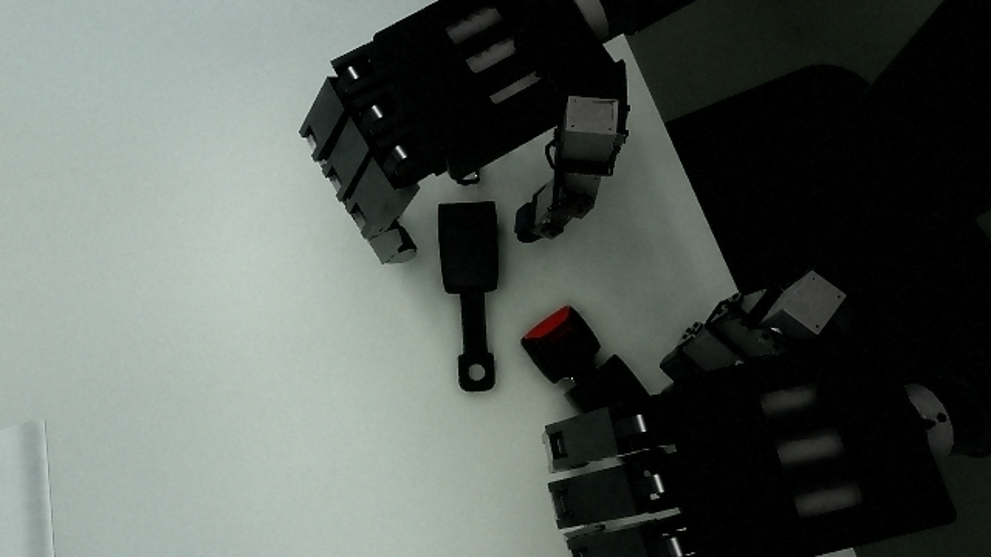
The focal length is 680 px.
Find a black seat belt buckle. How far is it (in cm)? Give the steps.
Position in the image: (476, 242)
Edges: (468, 203), (468, 391)
Apparent size = 391 - 203 = 188 px
Real size ≈ 15.7 cm
Depth = focal length × real size / apparent size = 680 × 15.7 / 188 = 56.8 cm
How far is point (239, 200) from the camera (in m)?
0.61
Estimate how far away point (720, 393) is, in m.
0.36
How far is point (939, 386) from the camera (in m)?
0.37
